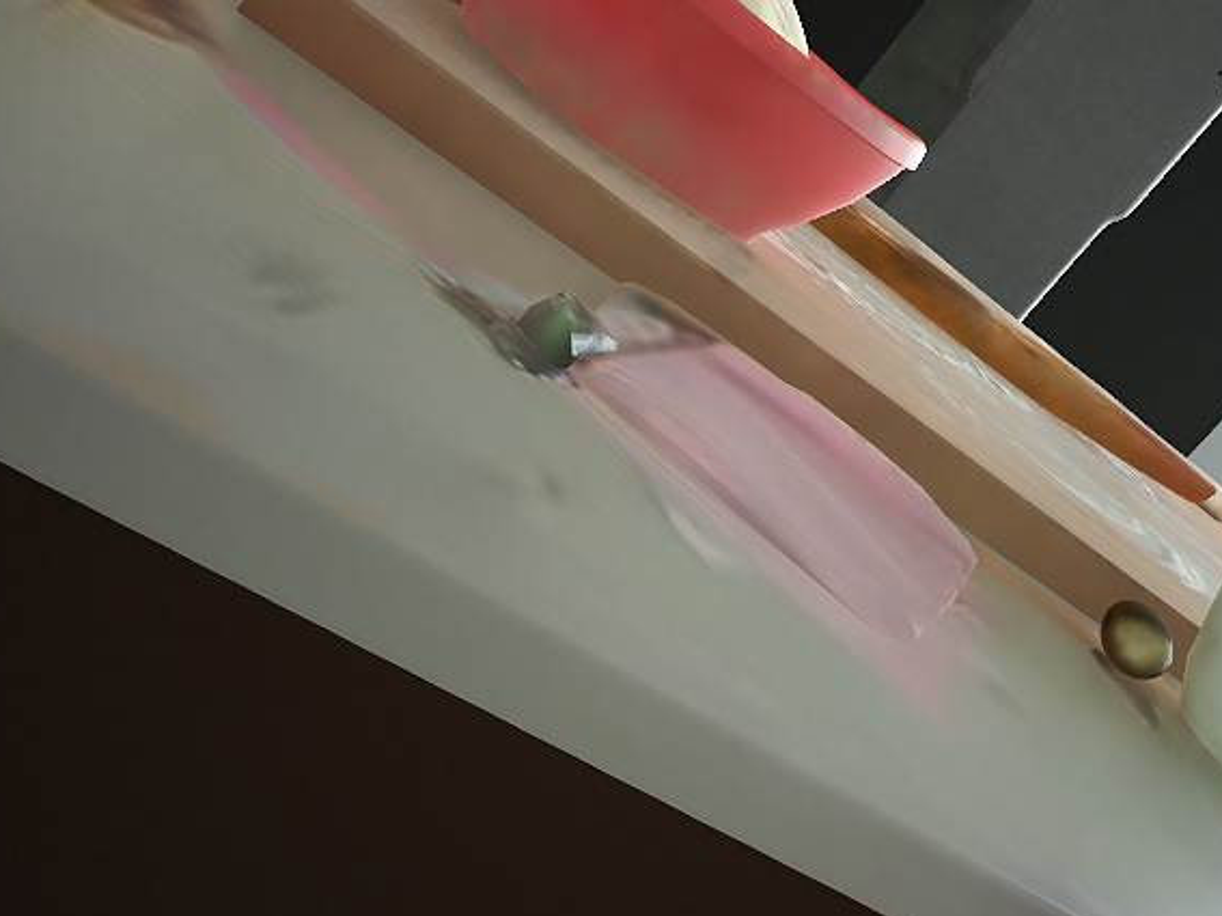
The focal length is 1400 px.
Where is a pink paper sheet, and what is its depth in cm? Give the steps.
Position in the image: (811, 483)
Opposite edges: (599, 306), (951, 603)
Size in pixels = √((951 - 599)² + (603 - 306)²) = 461 px
Actual size ≈ 10.1 cm
Depth = focal length × actual size / size in pixels = 1400 × 10.1 / 461 = 30.7 cm
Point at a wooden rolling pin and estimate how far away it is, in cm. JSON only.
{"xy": [1022, 363], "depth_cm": 68.6}
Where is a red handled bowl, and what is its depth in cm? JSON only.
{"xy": [785, 160], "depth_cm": 38.5}
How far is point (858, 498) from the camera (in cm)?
32.2
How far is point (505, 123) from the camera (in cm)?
33.2
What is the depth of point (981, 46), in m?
1.029
